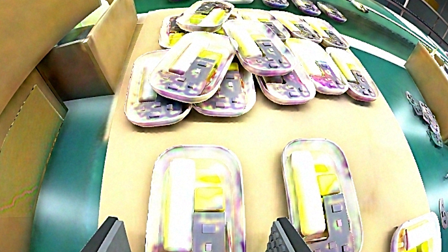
Question: what in-plane offset gets the end effector aligned with the cardboard box at x=27, y=8 in the wrist cam view
Give it in mm.
Answer: 111 millimetres to the left / 126 millimetres up.

Question: From the tips of the fingers, how far is it to the casing at x=322, y=187 in mm?
Answer: 82 millimetres.

Question: Estimate the distance between the fingertips and pixel x=322, y=84. Give it in mm.
Answer: 160 millimetres.

Question: distance left right from fingers to pixel x=193, y=142 in mm?
Answer: 3 millimetres to the left.

